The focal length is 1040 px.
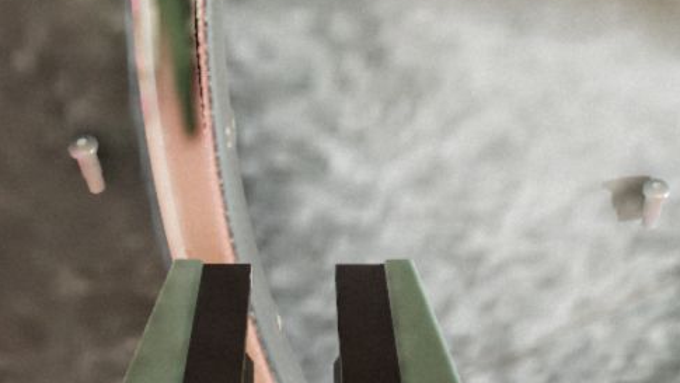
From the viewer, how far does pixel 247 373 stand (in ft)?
0.532

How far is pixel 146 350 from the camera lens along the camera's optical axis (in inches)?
5.36

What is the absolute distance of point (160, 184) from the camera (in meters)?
0.188

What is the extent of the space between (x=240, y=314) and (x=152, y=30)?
0.053 m

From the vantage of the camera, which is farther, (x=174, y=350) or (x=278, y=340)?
(x=278, y=340)

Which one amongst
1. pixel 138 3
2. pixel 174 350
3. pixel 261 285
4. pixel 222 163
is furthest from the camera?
pixel 261 285

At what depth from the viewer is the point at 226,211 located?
0.641ft

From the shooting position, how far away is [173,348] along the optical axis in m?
0.137

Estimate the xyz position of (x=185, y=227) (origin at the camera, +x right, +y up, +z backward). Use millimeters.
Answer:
(-29, -7, -195)

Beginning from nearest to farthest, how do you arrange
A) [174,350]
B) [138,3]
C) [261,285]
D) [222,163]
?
[174,350] < [138,3] < [222,163] < [261,285]

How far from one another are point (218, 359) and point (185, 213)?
0.062 metres

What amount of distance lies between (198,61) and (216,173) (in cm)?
2.3

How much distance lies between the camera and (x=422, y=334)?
0.141 m

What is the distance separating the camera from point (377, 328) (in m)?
0.144

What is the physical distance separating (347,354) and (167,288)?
0.030 meters

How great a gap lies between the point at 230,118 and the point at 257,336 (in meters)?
0.048

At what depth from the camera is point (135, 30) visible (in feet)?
0.558

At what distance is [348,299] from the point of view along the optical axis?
0.151 meters

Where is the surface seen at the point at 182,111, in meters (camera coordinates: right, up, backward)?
(-0.027, 0.014, -0.181)

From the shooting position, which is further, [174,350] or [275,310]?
[275,310]

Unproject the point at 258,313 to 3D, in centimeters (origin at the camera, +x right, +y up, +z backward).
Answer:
(-1.7, -2.5, -21.4)

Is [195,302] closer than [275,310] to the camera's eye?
Yes
